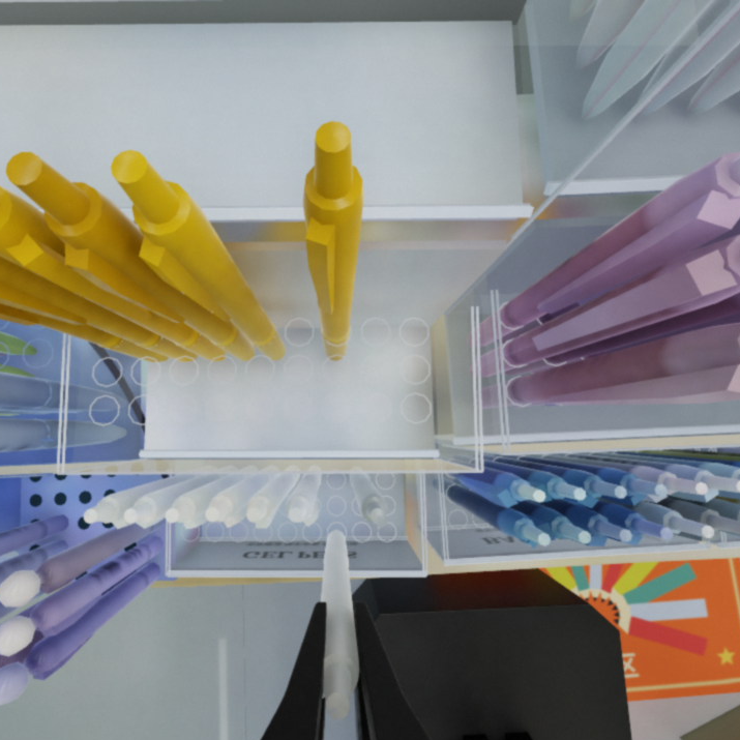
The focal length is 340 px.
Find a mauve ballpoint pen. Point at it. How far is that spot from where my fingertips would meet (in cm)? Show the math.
Where the fingertips would meet: at (340, 613), depth: about 11.0 cm
Mauve ballpoint pen: at (663, 285), depth: about 7.0 cm
Forward = object depth - fingertip depth = 7.0 - 11.0 = -4.0 cm
Right of the fingertips: about 6.7 cm
Down from the fingertips: about -9.4 cm
Distance = sqrt(forward^2 + right^2 + down^2) = sqrt((-4.0)^2 + 6.7^2 + (-9.4)^2) = 12.2 cm
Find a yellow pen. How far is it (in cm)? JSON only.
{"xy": [327, 181], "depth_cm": 5.7}
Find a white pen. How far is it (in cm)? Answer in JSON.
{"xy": [344, 648], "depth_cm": 9.0}
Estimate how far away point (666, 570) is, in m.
1.016
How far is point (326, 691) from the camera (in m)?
0.080
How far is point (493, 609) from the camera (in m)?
0.772
